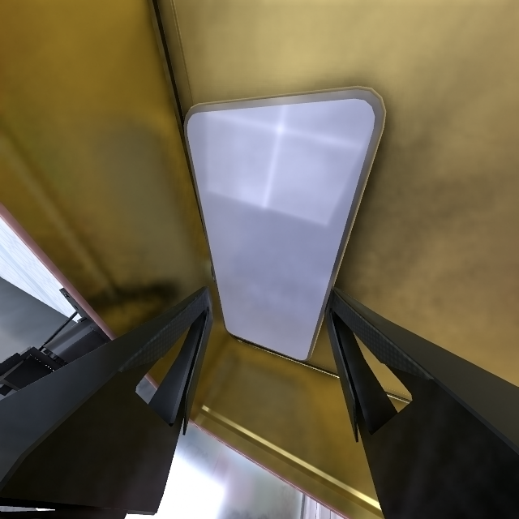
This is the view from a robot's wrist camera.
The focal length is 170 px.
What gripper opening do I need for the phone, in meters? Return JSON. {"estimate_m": 0.076}
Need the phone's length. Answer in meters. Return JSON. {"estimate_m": 0.137}
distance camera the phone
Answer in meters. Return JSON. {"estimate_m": 0.059}
